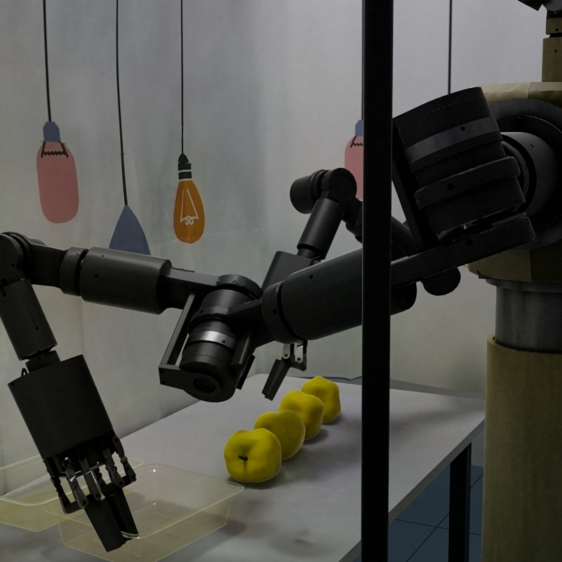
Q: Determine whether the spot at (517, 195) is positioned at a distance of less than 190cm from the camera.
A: yes
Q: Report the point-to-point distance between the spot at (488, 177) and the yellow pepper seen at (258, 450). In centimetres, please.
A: 64.4cm
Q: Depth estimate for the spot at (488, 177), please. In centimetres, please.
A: 85.7cm
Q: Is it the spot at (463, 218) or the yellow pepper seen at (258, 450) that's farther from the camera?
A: the yellow pepper seen at (258, 450)
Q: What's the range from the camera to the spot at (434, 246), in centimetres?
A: 93.3cm
